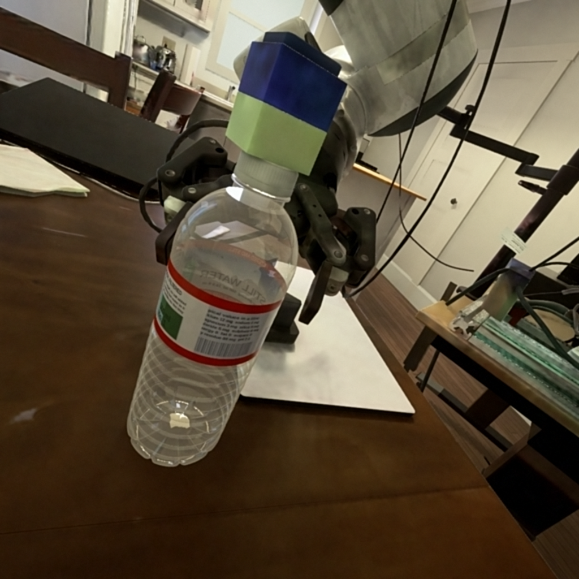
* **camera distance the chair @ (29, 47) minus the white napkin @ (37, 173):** 21.9 centimetres
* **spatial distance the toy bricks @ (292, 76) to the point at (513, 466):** 67.8 centimetres
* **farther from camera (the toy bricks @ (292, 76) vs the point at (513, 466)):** the point at (513, 466)
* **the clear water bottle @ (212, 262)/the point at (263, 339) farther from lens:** the point at (263, 339)
